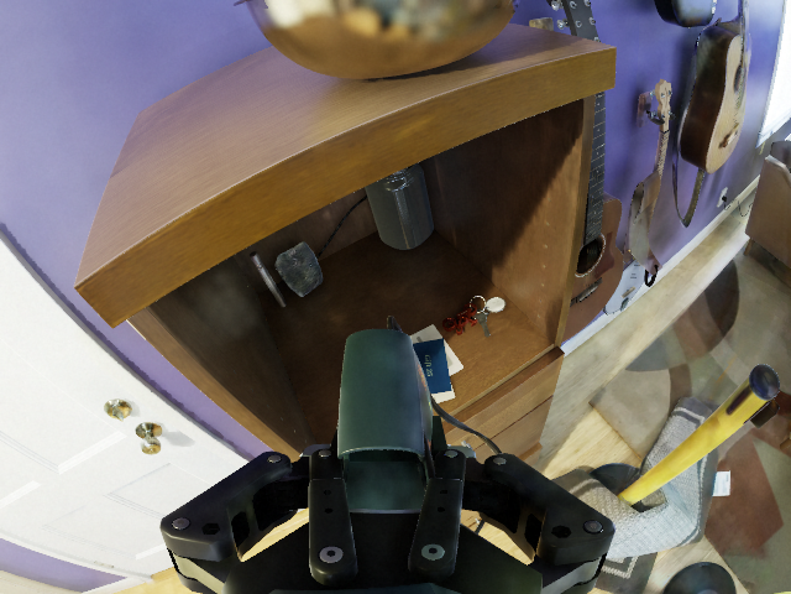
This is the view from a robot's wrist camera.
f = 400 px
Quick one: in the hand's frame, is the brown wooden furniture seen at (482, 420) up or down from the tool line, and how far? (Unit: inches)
The gripper should go 5.5 in down.
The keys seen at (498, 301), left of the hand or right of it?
Going by the photo, right.
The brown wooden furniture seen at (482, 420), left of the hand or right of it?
Going by the photo, right.
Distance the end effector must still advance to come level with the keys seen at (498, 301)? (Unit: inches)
Approx. 15.0 in.
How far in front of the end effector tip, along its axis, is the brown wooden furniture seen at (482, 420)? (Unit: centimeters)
29.3 cm more.
